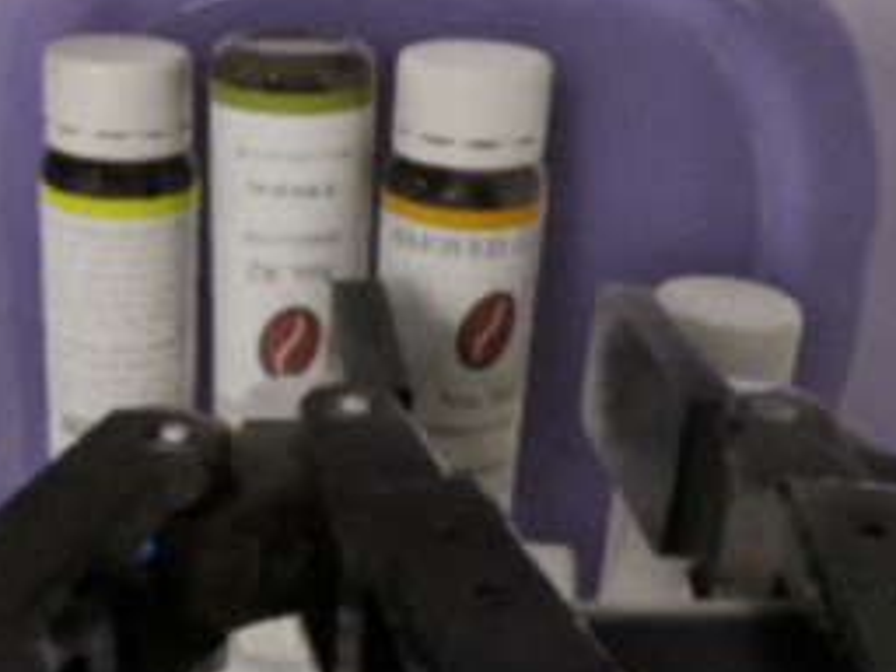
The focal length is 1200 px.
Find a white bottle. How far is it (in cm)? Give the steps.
Position in the image: (110, 362)
Edge pixels: (46, 304), (195, 304)
Apparent size = 195 - 46 = 149 px
Real size ~ 2.3 cm
Depth = focal length * real size / apparent size = 1200 * 2.3 / 149 = 18.5 cm
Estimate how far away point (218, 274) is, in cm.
17.9
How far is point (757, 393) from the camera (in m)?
0.130
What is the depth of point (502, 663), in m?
0.081
